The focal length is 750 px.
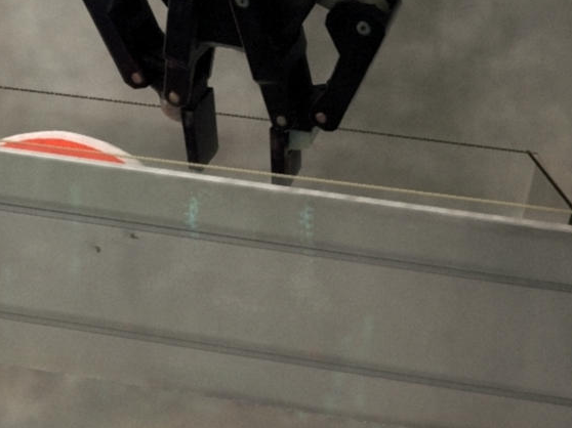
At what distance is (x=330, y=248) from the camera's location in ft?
0.925

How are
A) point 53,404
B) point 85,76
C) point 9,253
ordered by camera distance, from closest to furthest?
1. point 9,253
2. point 85,76
3. point 53,404

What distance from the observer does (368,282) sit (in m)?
0.284

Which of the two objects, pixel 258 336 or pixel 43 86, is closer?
pixel 258 336

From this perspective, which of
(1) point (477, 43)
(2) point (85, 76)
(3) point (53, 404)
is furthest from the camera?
(3) point (53, 404)

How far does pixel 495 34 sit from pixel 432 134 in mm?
67

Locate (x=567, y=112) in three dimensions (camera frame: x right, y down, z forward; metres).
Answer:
(0.161, -0.058, 0.421)

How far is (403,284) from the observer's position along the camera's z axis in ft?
0.925

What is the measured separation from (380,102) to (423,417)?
200mm

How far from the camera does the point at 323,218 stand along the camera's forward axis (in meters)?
0.279

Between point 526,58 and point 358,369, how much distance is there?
220 mm

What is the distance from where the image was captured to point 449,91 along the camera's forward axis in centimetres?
42.8

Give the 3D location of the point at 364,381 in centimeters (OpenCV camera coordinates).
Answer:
(3.1, 6.6, 29.7)

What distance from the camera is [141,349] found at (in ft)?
1.006

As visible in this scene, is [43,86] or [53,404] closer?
[43,86]

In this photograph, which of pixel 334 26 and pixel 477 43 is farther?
pixel 477 43

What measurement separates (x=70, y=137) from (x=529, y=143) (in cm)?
25.4

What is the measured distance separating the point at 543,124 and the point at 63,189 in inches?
10.76

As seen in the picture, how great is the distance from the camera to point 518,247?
27.1 cm

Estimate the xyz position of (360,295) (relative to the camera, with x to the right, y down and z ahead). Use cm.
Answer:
(2.8, 3.1, 28.6)

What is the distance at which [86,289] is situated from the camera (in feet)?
0.991

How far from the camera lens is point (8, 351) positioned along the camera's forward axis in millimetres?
316

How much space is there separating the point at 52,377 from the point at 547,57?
382mm
